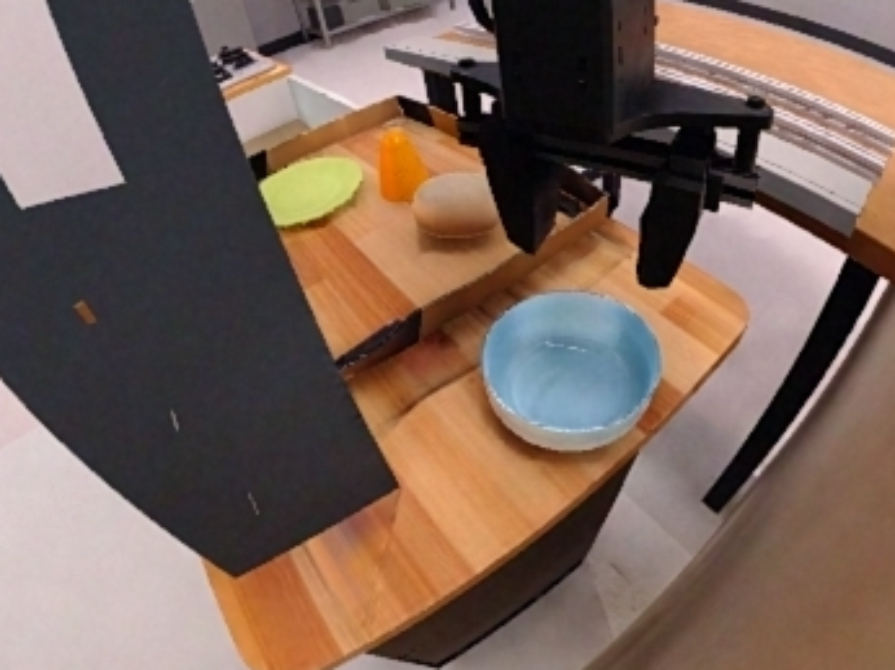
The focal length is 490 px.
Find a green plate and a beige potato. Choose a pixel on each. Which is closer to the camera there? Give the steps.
Green plate: at (316, 177), depth ~ 39.3 cm
Beige potato: at (456, 197), depth ~ 27.4 cm
Depths: 27.4 < 39.3
Closer to the camera: beige potato
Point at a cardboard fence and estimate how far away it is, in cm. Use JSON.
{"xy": [446, 306], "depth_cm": 24.0}
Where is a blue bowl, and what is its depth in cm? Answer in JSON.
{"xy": [583, 402], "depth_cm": 19.7}
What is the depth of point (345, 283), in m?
0.290
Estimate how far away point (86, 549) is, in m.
0.676
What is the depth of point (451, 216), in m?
0.276
